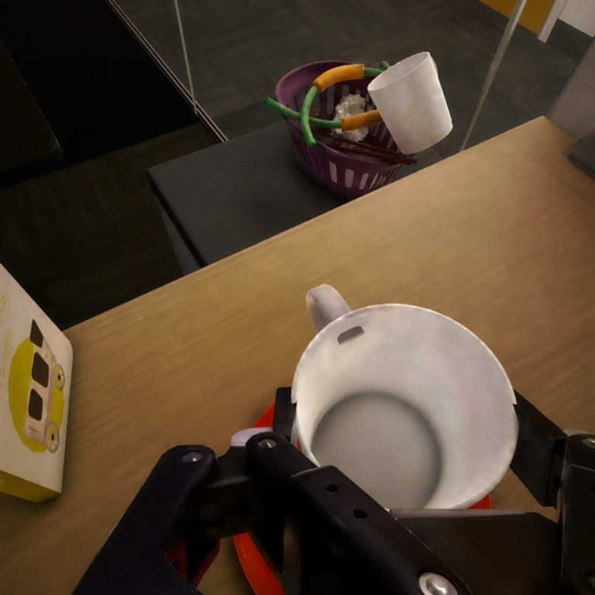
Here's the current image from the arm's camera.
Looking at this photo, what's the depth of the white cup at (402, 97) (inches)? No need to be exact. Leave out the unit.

18

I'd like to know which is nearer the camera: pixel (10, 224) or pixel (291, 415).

pixel (291, 415)

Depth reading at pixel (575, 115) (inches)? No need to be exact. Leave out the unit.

16

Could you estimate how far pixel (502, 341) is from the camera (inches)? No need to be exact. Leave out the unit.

11

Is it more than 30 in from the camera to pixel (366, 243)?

no

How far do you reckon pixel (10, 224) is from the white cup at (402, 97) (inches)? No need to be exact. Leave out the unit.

51

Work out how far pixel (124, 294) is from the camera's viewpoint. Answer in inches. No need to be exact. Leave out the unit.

47

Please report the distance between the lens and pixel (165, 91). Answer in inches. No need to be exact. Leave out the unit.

66

